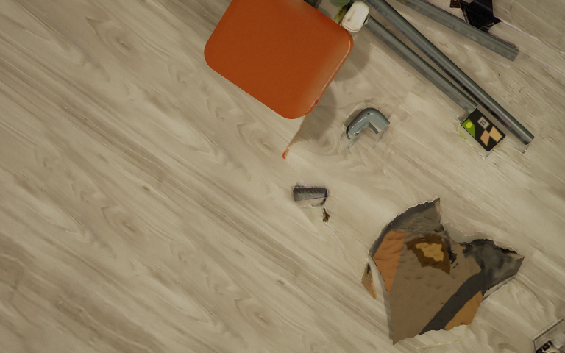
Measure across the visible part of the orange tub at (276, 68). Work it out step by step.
True span ≈ 22.8 cm
Edge pixels: (224, 12), (330, 83)
Apparent span = √((330 − 224)² + (83 − 12)²) = 128 px
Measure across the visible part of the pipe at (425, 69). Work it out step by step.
True span ≈ 31.7 cm
Edge pixels: (366, 20), (474, 110)
Apparent span = √((474 − 366)² + (110 − 20)²) = 141 px
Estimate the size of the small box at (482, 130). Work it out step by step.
True span ≈ 9.6 cm
Edge pixels: (467, 114), (496, 144)
Apparent span = √((496 − 467)² + (144 − 114)²) = 42 px
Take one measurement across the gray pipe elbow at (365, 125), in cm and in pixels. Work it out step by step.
True span ≈ 9.5 cm
Edge pixels: (349, 139), (381, 112)
Apparent span = √((381 − 349)² + (139 − 112)²) = 42 px
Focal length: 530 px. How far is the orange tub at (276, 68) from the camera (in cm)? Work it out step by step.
Depth = focal length × true span ÷ apparent span = 530 × 22.8 ÷ 128 = 94.4 cm
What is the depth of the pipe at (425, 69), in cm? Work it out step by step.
Depth = focal length × true span ÷ apparent span = 530 × 31.7 ÷ 141 = 119.2 cm
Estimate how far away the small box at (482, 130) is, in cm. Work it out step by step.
Depth = focal length × true span ÷ apparent span = 530 × 9.6 ÷ 42 = 121.1 cm
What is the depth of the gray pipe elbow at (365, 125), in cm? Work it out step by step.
Depth = focal length × true span ÷ apparent span = 530 × 9.5 ÷ 42 = 119.9 cm
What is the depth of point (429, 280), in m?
1.269
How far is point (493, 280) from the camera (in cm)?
128.5
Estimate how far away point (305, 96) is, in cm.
96.7
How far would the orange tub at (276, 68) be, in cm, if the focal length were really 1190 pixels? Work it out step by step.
Depth = focal length × true span ÷ apparent span = 1190 × 22.8 ÷ 128 = 212.0 cm
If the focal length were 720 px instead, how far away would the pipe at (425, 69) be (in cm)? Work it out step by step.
Depth = focal length × true span ÷ apparent span = 720 × 31.7 ÷ 141 = 161.9 cm
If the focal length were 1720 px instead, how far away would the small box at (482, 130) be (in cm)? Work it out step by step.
Depth = focal length × true span ÷ apparent span = 1720 × 9.6 ÷ 42 = 393.1 cm
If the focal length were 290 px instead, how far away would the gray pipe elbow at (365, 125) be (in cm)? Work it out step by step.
Depth = focal length × true span ÷ apparent span = 290 × 9.5 ÷ 42 = 65.6 cm
